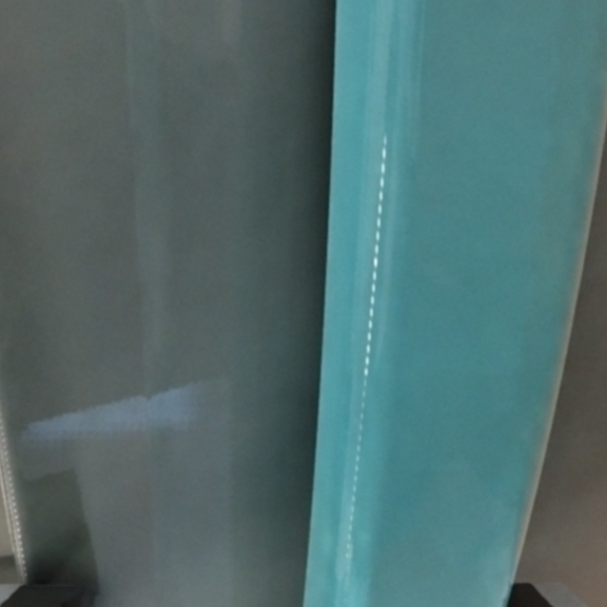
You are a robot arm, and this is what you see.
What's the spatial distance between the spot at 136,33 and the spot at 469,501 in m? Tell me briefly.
Best guess: 0.059 metres.
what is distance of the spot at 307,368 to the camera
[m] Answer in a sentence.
It's 0.078 metres away.
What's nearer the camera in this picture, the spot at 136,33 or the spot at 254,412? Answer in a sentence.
That would be the spot at 136,33.
